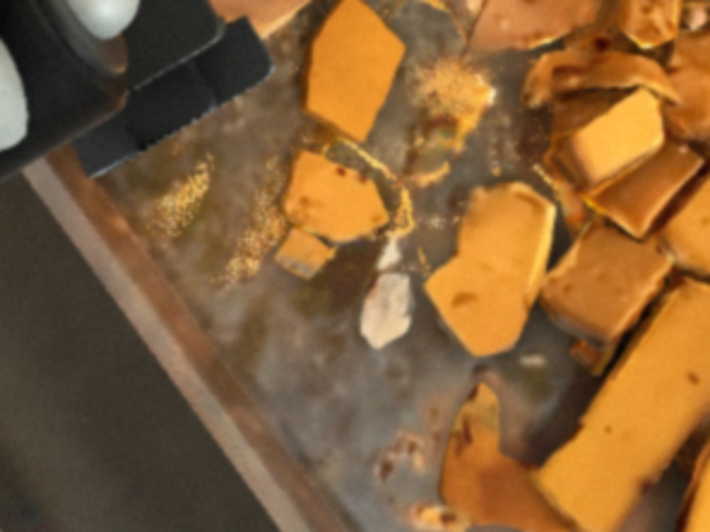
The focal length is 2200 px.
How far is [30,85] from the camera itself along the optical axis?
0.539m

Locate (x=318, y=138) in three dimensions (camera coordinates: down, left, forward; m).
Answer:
(-0.057, 0.016, 0.984)

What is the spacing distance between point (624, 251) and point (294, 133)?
0.161 meters

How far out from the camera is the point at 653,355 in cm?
100.4

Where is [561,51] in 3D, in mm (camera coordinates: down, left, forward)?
(-101, -97, 1029)

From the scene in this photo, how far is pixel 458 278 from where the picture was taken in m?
0.995

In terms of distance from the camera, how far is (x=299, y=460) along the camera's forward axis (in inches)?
37.86

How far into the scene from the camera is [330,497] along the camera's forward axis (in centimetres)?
96.5

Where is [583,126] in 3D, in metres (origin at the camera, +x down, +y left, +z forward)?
(-0.065, -0.106, 1.019)

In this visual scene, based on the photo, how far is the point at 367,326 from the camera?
978 millimetres

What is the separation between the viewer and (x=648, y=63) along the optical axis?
102.1 cm

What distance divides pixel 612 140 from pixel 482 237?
7.4cm

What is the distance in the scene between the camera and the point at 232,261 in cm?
96.1

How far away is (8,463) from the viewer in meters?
1.734
